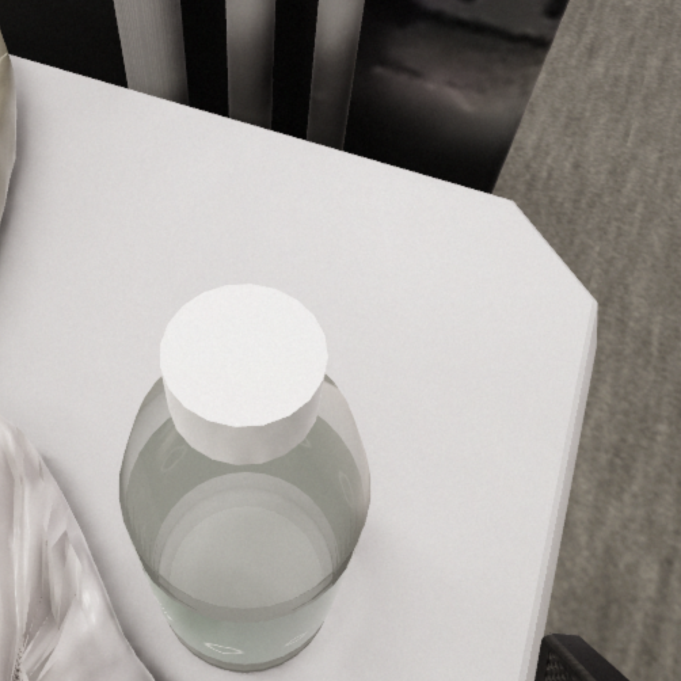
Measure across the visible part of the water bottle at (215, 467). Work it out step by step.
Physical size: about 5.7 cm
Endpoints: (128, 439), (366, 518)
Apparent size = sqrt((366 - 128)^2 + (518 - 439)^2) = 251 px
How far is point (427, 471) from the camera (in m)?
0.280
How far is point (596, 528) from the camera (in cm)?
83.4
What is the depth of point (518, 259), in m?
0.341
